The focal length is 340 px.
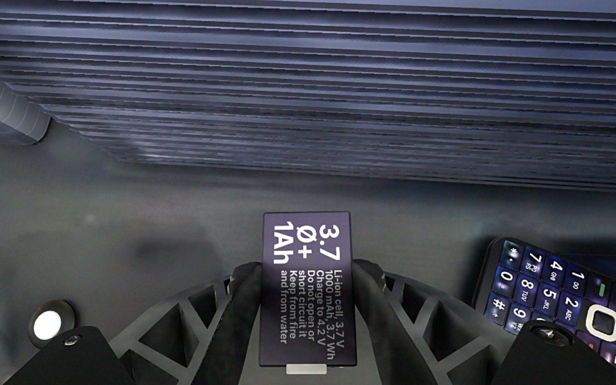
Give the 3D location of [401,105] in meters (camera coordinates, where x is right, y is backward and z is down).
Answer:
(0.038, -0.137, -0.035)

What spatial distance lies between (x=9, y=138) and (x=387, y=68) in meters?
0.249

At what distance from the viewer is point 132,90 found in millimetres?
142

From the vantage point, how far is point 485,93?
122 mm

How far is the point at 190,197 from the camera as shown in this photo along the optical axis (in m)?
0.220

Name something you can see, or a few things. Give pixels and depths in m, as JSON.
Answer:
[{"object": "phone battery", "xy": [302, 266], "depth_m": 0.117}]

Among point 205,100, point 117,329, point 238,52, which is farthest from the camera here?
point 117,329

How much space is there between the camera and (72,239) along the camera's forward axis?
0.704 ft

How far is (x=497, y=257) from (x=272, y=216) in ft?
0.458

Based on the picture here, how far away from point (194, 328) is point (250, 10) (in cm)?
8.5

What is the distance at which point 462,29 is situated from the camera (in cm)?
9.6

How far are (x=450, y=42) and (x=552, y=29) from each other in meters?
0.027

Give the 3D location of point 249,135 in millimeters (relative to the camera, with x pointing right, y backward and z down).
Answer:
(-31, -177, -30)

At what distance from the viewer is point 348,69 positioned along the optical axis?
11.6cm

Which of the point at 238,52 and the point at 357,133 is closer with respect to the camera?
the point at 238,52

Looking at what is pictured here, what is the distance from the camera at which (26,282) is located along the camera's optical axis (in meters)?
0.208

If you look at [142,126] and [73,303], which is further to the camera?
[73,303]

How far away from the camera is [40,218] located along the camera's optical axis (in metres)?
0.219
